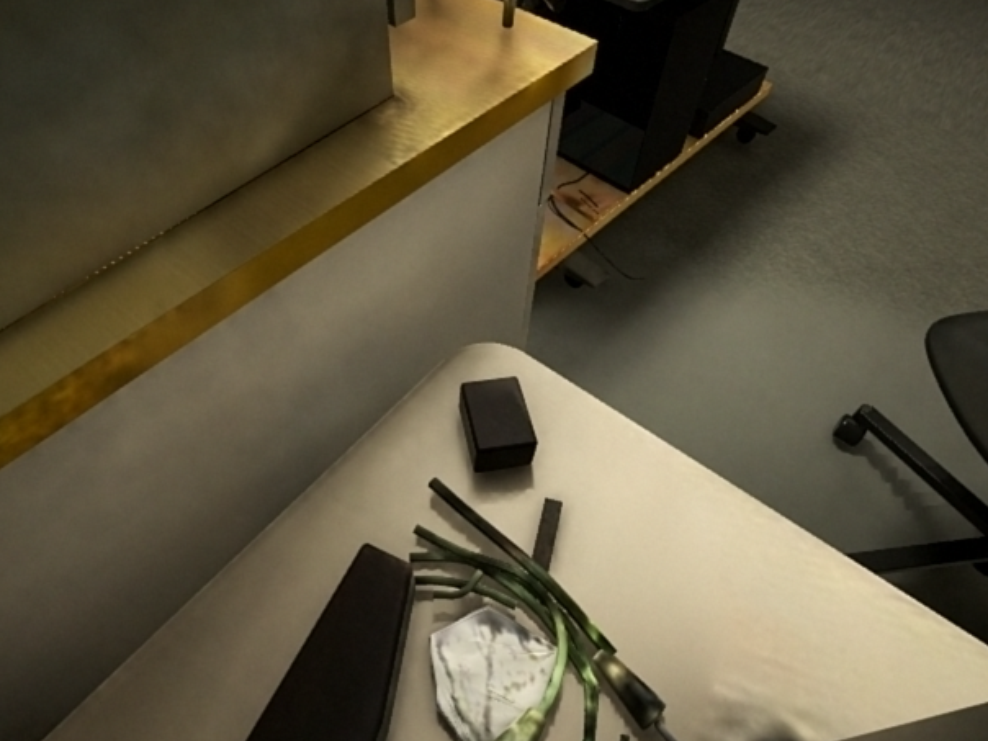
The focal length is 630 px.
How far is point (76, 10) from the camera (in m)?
0.27
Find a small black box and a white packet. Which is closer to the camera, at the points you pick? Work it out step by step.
Small black box: pixel (501, 437), depth ≈ 44.3 cm
White packet: pixel (494, 656), depth ≈ 37.7 cm
Comparison: 37.7 < 44.3
Closer: white packet
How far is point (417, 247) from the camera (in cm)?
49.6
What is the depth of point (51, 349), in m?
0.30
